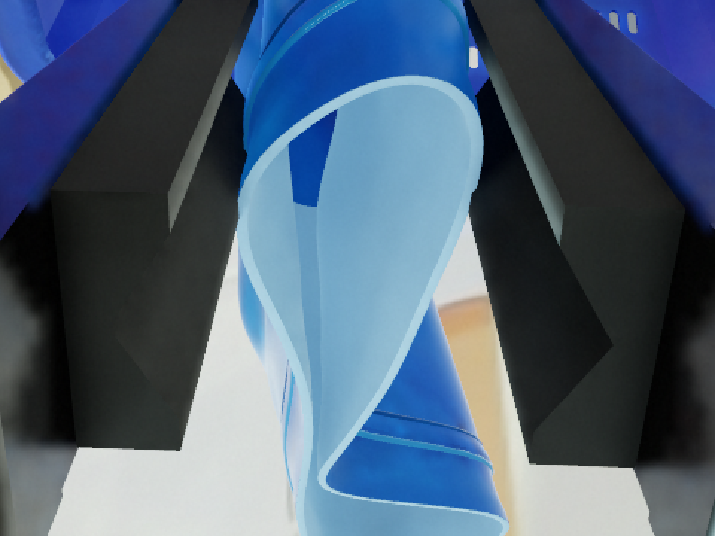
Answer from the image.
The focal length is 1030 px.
Prompt: What is the distance between the camera and the spot at pixel <106, 356> in mm?
Response: Approximately 70 mm

Prompt: If I drew a straight line from the spot at pixel <255, 115> to the spot at pixel <425, 442>, how long would it be in mm?
Response: Approximately 103 mm

Prompt: What's the depth of the spot at pixel <242, 87> in this frame in mm?
Response: Approximately 235 mm

Prompt: So how far is the spot at pixel <106, 356> from the spot at pixel <289, 477> in mm?
Response: Approximately 128 mm

Prompt: Give me the depth of the spot at pixel <289, 477>. I need it in mm.
Response: Approximately 193 mm

Prompt: What's the z-distance of the spot at pixel <425, 442> from the camera in mm?
Response: Approximately 199 mm

Prompt: Guess how far the spot at pixel <91, 207> is from the lens. I need it in mm.
Response: Approximately 65 mm

Prompt: From this vantage point, how far off is the spot at pixel <255, 115> in mm?
Response: Approximately 112 mm

